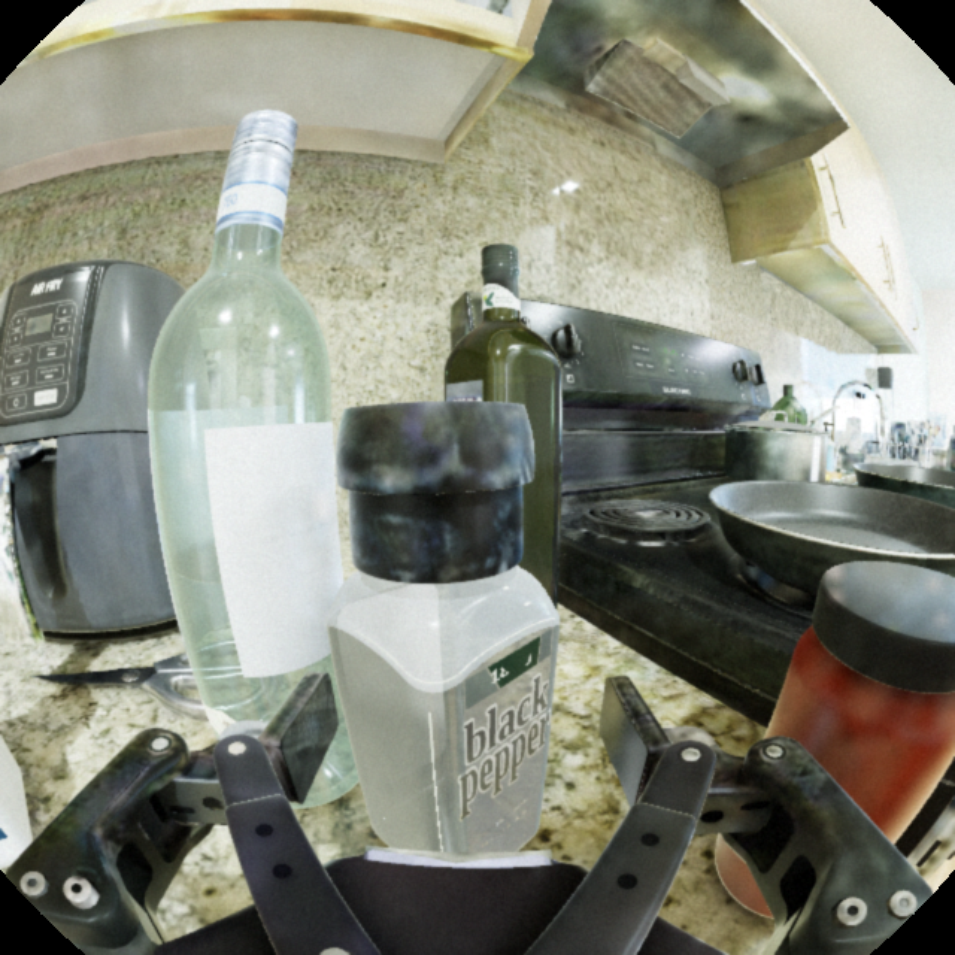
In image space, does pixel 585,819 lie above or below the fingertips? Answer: In the photo, pixel 585,819 is below the fingertips.
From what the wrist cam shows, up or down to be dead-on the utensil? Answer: Go down.
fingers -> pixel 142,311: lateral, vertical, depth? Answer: 0.260 m left, 0.187 m up and 0.135 m forward.
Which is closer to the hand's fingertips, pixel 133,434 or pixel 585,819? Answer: Pixel 585,819, it's closer.
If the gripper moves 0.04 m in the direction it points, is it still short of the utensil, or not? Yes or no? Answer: Yes.
